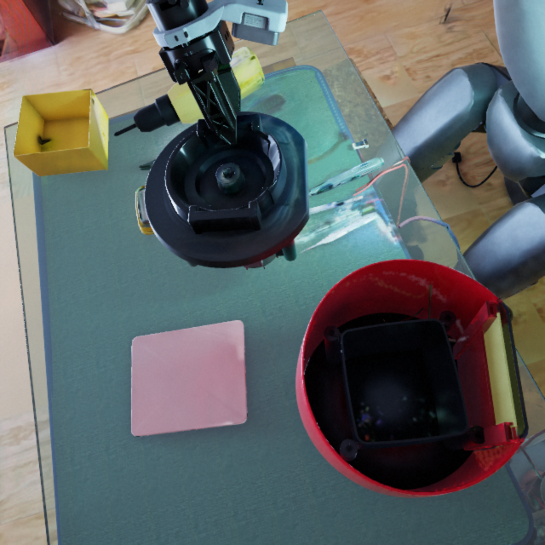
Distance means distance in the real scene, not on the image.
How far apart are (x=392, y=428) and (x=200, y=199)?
31.6cm

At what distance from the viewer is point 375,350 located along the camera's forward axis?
0.519 metres

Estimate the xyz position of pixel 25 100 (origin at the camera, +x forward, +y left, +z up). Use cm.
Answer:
(72.7, 38.7, 27.1)

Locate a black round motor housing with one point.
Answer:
[201, 191]

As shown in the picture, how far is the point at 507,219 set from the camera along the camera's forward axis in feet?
2.052

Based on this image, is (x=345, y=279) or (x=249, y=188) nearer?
(x=345, y=279)

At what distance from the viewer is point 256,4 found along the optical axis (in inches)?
15.50

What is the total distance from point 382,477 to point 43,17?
211.3 centimetres

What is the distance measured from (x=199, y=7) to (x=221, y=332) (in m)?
0.361

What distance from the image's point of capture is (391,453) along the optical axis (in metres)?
0.494

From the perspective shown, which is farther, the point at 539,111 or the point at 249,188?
the point at 539,111

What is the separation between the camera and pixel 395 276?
1.424 ft

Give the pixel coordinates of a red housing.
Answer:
(407, 283)

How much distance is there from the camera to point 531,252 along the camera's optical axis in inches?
23.47

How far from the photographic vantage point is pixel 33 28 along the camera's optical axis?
5.876 ft

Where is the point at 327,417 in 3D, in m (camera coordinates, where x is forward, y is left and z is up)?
(0.517, -0.061, -0.162)

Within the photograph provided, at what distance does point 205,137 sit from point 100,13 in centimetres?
170.8

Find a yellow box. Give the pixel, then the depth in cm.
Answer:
(73,133), 74.8 cm

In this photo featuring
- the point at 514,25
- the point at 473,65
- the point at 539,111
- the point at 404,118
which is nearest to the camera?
the point at 514,25

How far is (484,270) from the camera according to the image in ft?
2.183
